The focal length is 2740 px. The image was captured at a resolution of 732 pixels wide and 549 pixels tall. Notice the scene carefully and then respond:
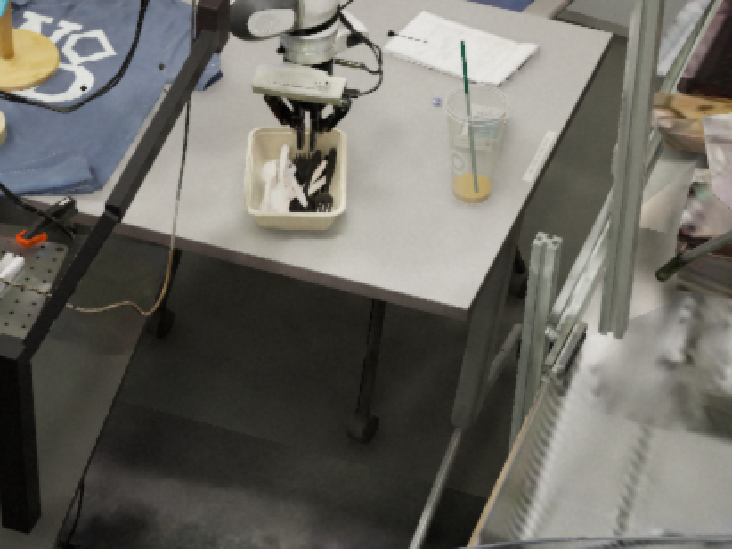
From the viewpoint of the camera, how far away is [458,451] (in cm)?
460.8

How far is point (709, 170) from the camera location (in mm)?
4096

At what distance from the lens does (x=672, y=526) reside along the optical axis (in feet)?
11.99

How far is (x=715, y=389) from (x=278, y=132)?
81.8cm

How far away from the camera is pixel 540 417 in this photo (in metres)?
3.81

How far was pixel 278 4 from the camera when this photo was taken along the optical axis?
3877mm

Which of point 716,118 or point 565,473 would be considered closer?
point 565,473

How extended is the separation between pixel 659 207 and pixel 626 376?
385 millimetres

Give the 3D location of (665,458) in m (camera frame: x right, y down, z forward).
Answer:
(0.410, 0.253, 3.751)

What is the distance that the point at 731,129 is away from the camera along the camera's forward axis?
4.17 m

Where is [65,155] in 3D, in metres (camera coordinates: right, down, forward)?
(-0.464, -0.183, 4.225)

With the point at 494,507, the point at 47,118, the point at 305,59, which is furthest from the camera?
the point at 47,118

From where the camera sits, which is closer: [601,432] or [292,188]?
[601,432]

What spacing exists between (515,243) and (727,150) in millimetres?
415

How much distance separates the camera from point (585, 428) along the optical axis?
12.447 ft

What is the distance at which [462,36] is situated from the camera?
14.761 feet

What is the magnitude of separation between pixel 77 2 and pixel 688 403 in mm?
1337
